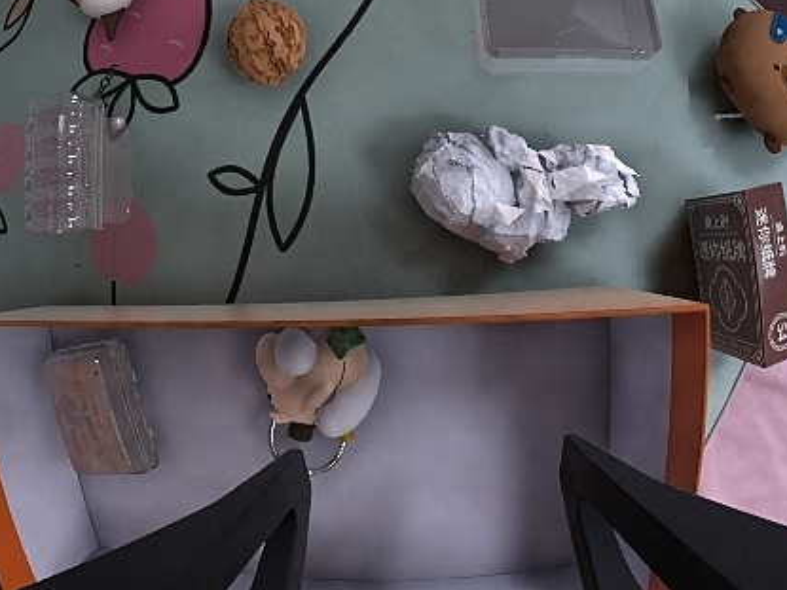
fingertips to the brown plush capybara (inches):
right 5, up 4, forward 3
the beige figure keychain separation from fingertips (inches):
2
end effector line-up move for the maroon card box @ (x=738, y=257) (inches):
right 4, up 1
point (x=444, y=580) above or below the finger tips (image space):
below
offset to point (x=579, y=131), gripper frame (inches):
right 2, up 3, forward 4
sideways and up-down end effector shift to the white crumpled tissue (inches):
right 1, up 2
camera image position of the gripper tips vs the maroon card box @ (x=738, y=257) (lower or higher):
lower
